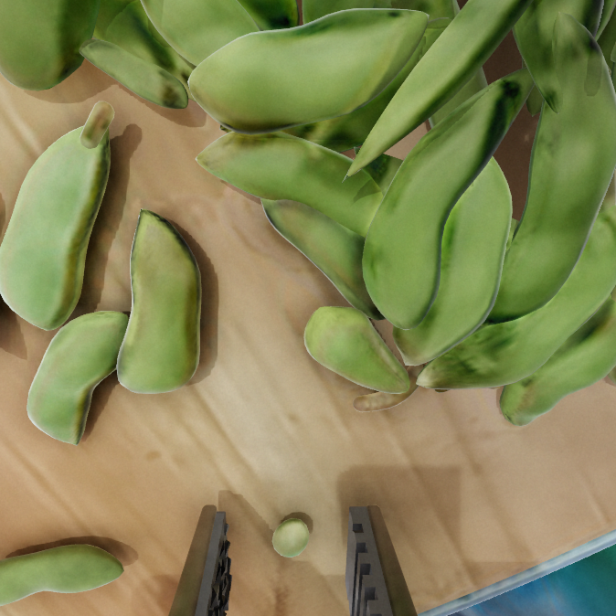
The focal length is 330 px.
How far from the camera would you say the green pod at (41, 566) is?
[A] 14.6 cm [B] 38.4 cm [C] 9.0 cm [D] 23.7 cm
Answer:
C
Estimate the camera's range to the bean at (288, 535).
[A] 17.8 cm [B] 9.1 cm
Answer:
B
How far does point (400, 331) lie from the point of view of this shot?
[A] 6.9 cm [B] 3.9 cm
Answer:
A
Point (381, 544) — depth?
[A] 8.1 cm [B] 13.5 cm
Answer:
A
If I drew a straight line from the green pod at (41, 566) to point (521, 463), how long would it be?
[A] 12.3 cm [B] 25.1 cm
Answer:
A
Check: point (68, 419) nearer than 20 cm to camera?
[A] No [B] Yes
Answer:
B
